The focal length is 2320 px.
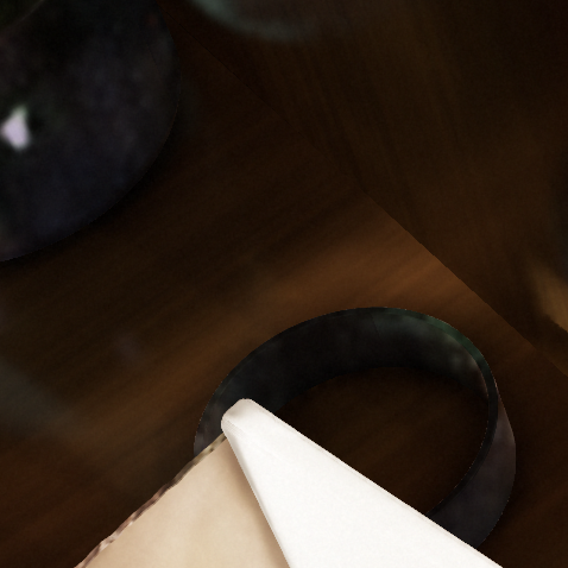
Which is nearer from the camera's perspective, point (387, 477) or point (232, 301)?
point (387, 477)

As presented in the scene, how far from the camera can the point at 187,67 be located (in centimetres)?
58.9

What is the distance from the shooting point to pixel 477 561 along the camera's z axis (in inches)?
14.02

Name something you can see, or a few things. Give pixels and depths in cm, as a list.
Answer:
- dark circular band (296,352): 49.5 cm

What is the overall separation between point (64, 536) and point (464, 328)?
9.7cm

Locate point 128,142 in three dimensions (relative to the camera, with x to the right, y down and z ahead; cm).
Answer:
(-3.7, -3.4, 55.2)

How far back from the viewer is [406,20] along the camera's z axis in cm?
44.0

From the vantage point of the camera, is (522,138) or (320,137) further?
(320,137)

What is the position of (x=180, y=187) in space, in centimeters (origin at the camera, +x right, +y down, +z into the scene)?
(-2.5, -2.3, 56.0)

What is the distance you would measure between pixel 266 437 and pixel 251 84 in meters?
0.203

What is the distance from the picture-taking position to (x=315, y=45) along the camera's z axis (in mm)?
504

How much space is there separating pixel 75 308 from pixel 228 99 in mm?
71

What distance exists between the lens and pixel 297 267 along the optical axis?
53.0 centimetres

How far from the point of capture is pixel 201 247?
544 millimetres

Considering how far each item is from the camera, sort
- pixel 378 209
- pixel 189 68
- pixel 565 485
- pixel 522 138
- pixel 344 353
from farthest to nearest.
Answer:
1. pixel 189 68
2. pixel 378 209
3. pixel 344 353
4. pixel 565 485
5. pixel 522 138

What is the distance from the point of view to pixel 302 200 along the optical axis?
54.5 centimetres

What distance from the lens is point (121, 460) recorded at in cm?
50.6

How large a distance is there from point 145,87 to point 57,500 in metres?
0.108
